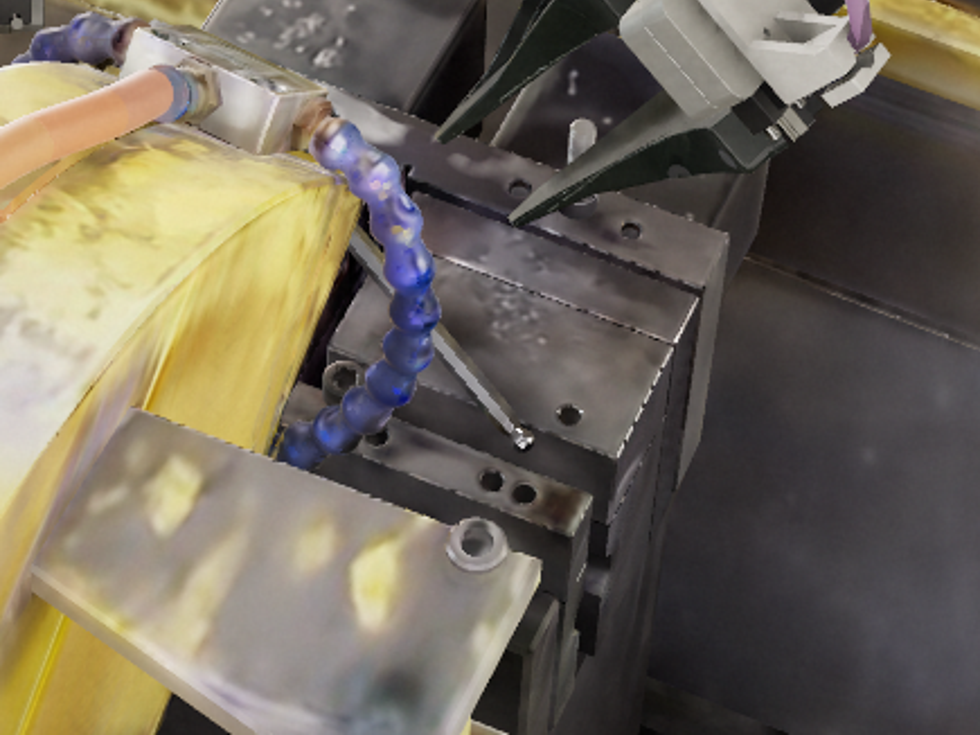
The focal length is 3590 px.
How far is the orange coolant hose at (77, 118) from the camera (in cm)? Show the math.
Actual size ≈ 1.4 cm
Endpoints: (69, 99), (90, 146)
Apparent size = √((90 - 69)² + (146 - 99)²) = 51 px
Distance from the camera = focal length × actual size / apparent size = 3590 × 1.4 / 51 = 98.5 cm
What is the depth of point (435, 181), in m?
1.35
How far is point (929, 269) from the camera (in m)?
1.65
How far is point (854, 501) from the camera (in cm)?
169.8
